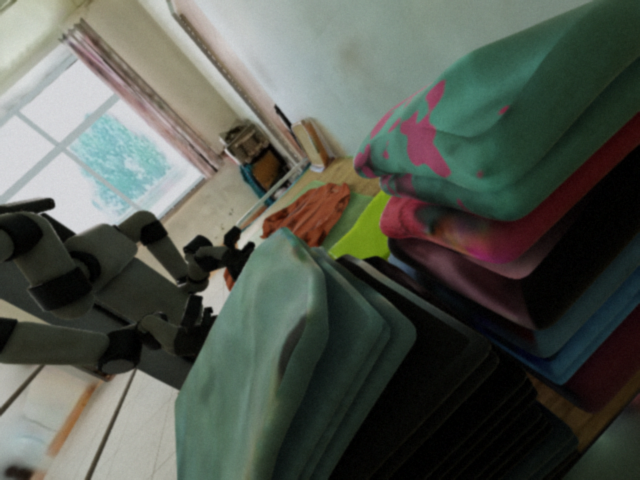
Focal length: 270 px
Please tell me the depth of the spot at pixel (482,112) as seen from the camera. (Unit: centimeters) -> That's 18.4 centimeters.
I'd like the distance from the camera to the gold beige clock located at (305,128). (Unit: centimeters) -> It's about 153.2 centimeters away.
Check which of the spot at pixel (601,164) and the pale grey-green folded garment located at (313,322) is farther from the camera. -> The spot at pixel (601,164) is farther.
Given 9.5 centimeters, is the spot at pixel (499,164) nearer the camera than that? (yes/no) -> No.
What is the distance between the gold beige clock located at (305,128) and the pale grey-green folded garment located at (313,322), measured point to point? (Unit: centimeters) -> That's roughly 152.4 centimeters.
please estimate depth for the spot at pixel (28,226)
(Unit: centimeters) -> The spot at pixel (28,226) sits about 54.8 centimeters away.
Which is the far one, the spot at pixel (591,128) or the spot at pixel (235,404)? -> The spot at pixel (235,404) is more distant.
